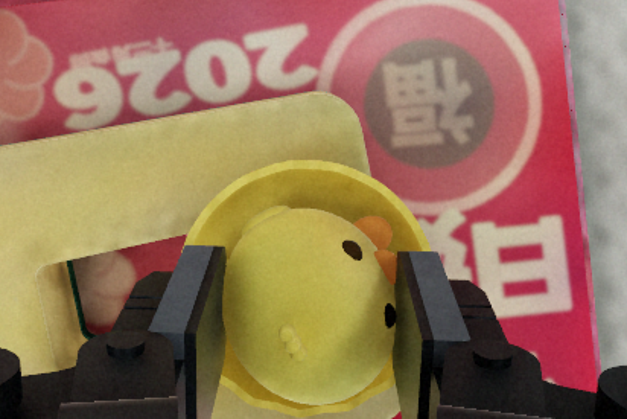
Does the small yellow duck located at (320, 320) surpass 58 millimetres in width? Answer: No.
